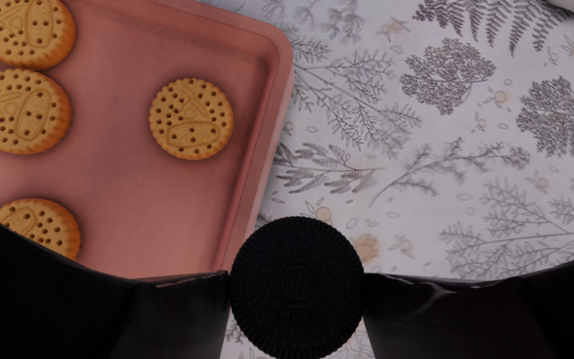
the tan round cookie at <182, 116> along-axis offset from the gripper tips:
3.8 inches
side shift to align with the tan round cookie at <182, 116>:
2.6 inches left
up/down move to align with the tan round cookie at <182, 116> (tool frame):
1.1 inches up
